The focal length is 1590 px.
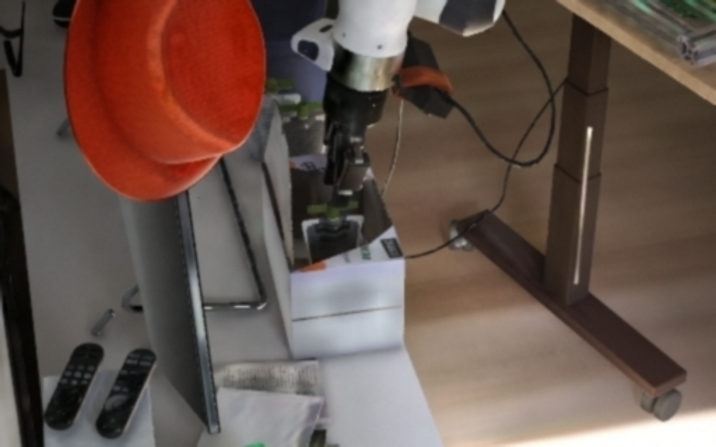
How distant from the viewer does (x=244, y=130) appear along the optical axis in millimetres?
1485

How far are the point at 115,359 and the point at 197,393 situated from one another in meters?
0.21

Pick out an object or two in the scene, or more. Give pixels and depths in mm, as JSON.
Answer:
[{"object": "black television", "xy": [171, 247], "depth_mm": 1659}, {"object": "red hat", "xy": [122, 85], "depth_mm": 1436}, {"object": "remote control", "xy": [112, 425], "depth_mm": 1632}]

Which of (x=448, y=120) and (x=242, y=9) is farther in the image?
(x=448, y=120)

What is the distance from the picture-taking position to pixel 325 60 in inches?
72.28

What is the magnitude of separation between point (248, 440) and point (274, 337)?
0.647 feet

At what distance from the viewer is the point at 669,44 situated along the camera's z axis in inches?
90.52

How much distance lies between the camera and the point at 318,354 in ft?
6.39

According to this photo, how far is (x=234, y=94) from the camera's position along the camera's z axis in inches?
58.25

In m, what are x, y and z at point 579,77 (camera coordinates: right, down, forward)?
(0.362, -0.238, 2.586)

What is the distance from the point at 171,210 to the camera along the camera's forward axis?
1616 mm

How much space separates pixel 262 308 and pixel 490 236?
1.05 meters

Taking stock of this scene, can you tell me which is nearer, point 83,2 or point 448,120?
point 83,2

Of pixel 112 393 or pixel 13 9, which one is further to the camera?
pixel 13 9

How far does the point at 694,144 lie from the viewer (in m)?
3.40

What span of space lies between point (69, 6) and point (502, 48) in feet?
4.67

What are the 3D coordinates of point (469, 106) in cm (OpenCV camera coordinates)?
(24.6, -25.9, 351.1)

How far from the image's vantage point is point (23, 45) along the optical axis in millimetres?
2536
